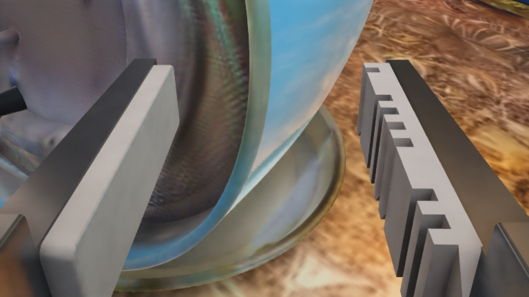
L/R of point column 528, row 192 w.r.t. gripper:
right
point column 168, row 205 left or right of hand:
left
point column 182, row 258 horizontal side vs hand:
left
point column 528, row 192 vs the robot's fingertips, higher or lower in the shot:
lower
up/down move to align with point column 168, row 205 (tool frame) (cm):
5.8 down
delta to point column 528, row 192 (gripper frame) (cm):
11.5 right, then 9.6 down, then 10.9 forward
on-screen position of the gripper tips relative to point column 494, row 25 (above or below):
below
